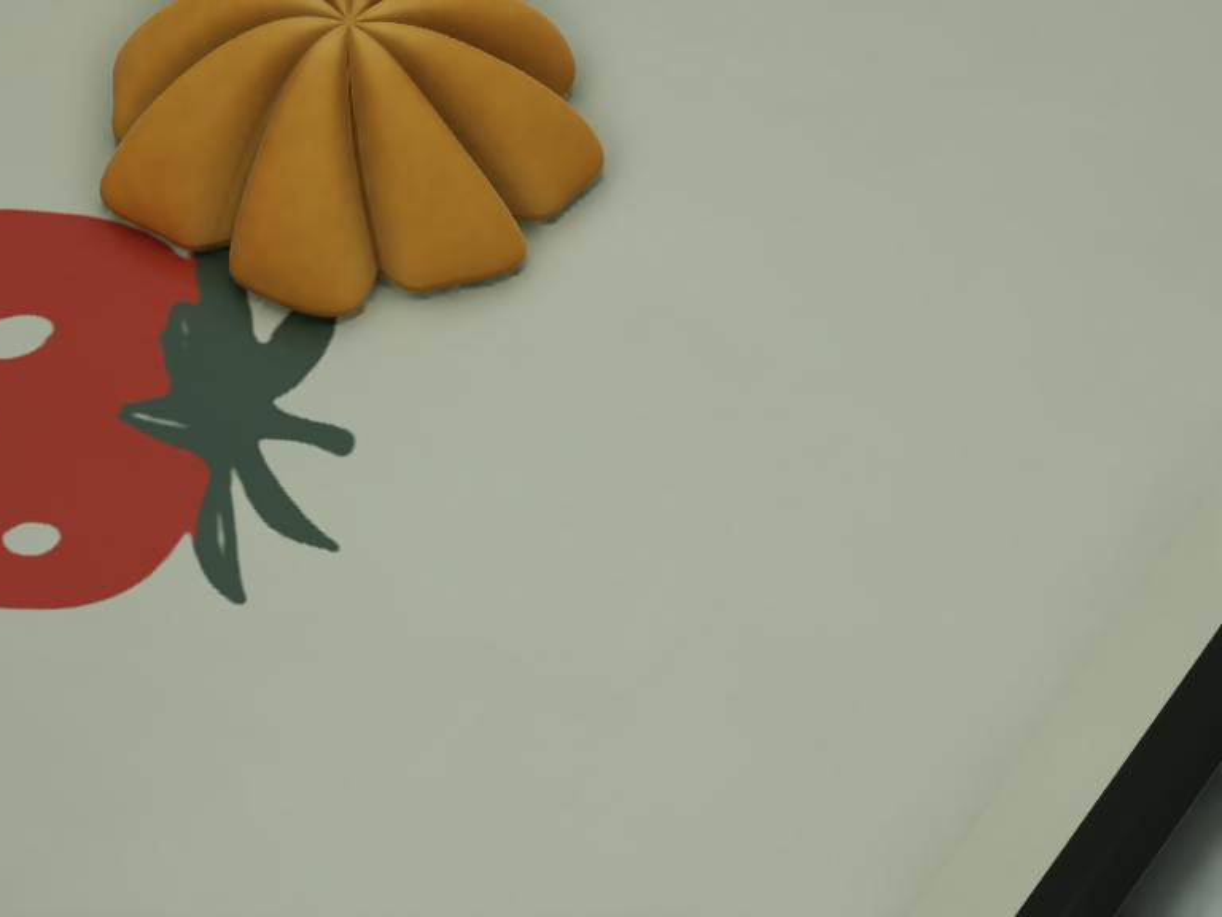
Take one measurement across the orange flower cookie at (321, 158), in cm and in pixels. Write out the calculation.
Physical span ≈ 4.6 cm
Opposite edges: (111, 158), (604, 158)
Apparent span = 604 - 111 = 493 px
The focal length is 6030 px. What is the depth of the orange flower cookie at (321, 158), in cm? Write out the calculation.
Depth = focal length · physical span / apparent span = 6030 · 4.6 / 493 = 56.3 cm
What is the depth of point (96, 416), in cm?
54.0
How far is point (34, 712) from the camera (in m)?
0.52
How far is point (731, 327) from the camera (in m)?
0.55
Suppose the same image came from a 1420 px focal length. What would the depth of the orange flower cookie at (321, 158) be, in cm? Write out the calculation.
Depth = focal length · physical span / apparent span = 1420 · 4.6 / 493 = 13.2 cm
